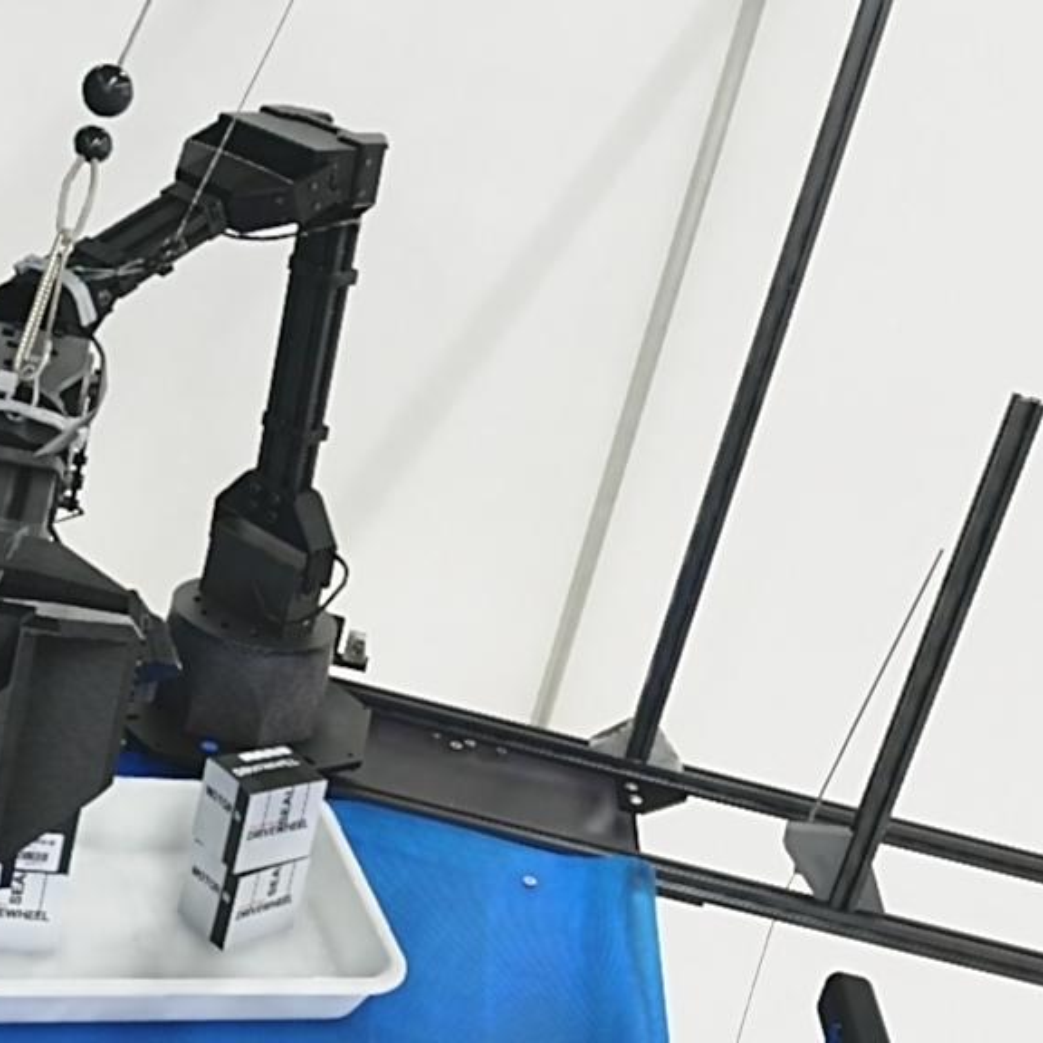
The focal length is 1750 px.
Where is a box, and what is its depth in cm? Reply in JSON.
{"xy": [205, 900], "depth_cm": 108.1}
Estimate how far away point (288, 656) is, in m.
1.237
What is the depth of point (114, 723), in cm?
41.6
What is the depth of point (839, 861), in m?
1.284
